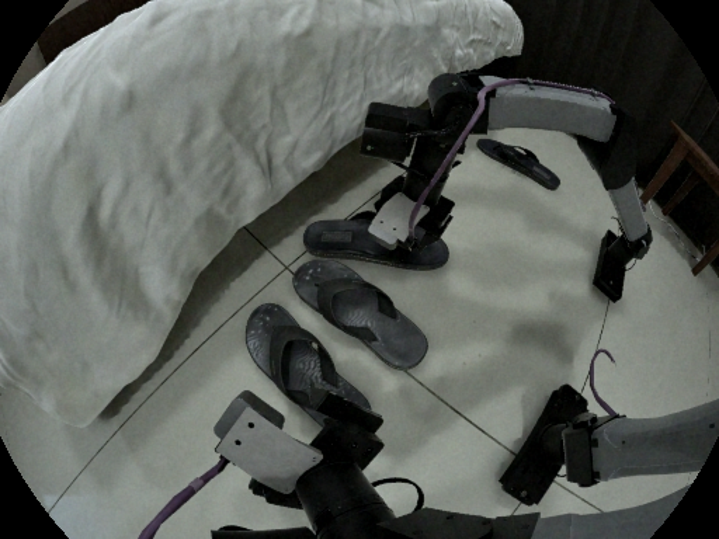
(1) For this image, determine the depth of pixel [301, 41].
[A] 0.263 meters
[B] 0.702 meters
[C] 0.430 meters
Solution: [A]
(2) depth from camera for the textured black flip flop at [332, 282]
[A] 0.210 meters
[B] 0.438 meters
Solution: [B]
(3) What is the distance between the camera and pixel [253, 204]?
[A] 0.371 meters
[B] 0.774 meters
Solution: [A]
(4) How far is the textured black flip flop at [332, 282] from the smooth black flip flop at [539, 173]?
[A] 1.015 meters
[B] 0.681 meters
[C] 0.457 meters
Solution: [B]
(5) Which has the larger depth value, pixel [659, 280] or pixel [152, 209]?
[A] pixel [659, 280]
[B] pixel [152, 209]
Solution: [A]
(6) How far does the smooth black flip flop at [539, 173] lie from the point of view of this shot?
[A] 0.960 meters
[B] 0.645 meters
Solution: [B]
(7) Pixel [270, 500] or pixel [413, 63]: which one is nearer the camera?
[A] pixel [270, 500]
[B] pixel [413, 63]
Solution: [A]
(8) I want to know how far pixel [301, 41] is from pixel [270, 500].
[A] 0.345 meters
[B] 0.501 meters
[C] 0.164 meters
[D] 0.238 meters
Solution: [B]
